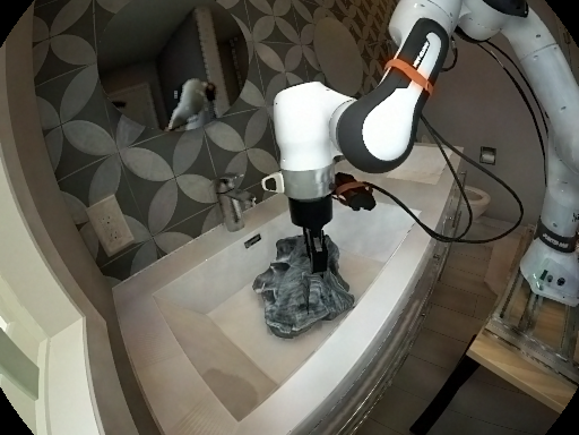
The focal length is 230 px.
**Depth reading at the faucet handle near (218,181)? Use mm. Use a full sentence.**
In camera coordinates, the faucet handle near (218,181) has a depth of 519 mm.

**Could you figure out which of the grey cloth near (288,301) and the spot at pixel (258,241) is farther away? Use a full sentence.**
Comparing how far the grey cloth near (288,301) and the spot at pixel (258,241) are from the camera, the farther is the spot at pixel (258,241).

**how about the chrome tap near (230,199), is it farther than 1200 mm from the camera**
No.

**Find the depth of the spot at pixel (219,119). Use mm. Use a full sentence.**
As far as I can tell, the spot at pixel (219,119) is 562 mm from the camera.

**I'd like to know the distance between the grey cloth near (288,301) and the faucet handle near (218,181). Use mm. Use a full sentence.**
The actual distance between the grey cloth near (288,301) and the faucet handle near (218,181) is close to 310 mm.

**closer to camera: the spot at pixel (325,407) or the spot at pixel (130,127)? Use a full sentence.**
For the spot at pixel (325,407) versus the spot at pixel (130,127), closer to the camera is the spot at pixel (325,407).

**What's the z-distance of the spot at pixel (373,111) from the camera? Use mm. Use a full sentence.**
Looking through the camera, the spot at pixel (373,111) is about 223 mm away.

